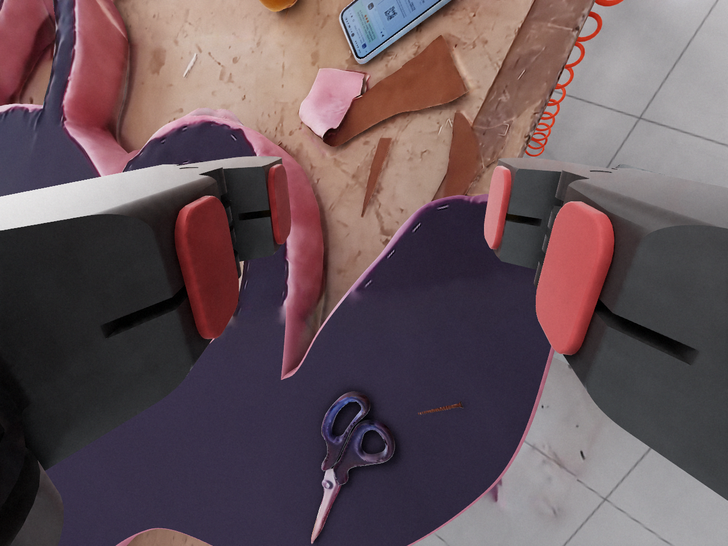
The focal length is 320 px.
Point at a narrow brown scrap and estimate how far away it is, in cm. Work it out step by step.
Pixel: (376, 164)
Opposite edges: (362, 210), (386, 137)
Size in the image = sqrt((386 - 362)^2 + (210 - 137)^2) = 77 px
True size ≈ 9.9 cm
Depth = focal length * true size / size in the image = 320 * 9.9 / 77 = 41.1 cm
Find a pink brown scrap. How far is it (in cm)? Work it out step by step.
Pixel: (349, 114)
Opposite edges: (300, 118), (452, 58)
Size in the image = sqrt((452 - 300)^2 + (118 - 58)^2) = 163 px
True size ≈ 20.9 cm
Depth = focal length * true size / size in the image = 320 * 20.9 / 163 = 41.0 cm
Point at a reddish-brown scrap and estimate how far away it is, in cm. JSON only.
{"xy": [485, 144], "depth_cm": 37.4}
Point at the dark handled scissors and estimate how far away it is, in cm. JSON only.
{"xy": [334, 475], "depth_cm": 36.7}
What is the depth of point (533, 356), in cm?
28.4
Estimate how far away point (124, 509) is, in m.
0.546
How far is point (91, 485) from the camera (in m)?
0.584
